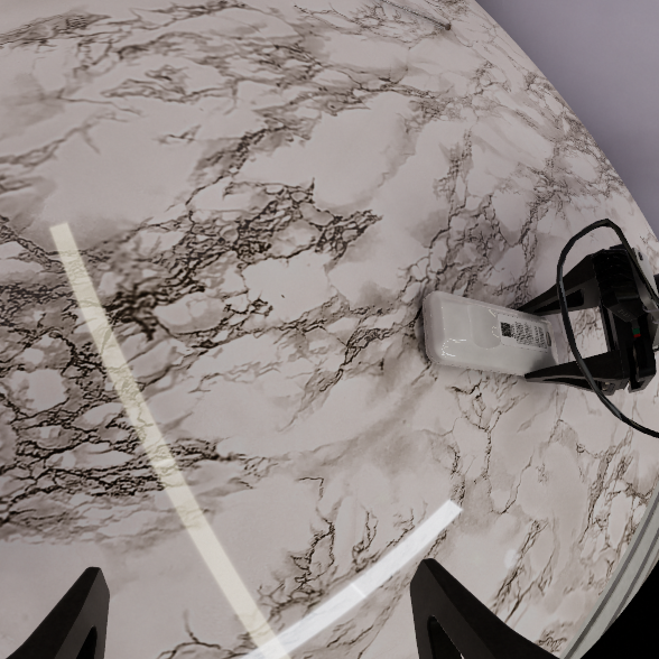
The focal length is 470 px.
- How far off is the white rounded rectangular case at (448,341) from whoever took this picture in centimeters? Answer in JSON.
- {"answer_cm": 30.9}
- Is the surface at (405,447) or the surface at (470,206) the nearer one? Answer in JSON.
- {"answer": "surface at (405,447)"}
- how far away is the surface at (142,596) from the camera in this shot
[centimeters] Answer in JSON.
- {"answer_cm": 19.4}
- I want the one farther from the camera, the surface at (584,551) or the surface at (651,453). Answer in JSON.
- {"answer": "surface at (651,453)"}
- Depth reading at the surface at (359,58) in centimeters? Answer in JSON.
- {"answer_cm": 42.2}
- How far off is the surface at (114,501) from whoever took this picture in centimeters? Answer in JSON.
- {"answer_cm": 20.4}
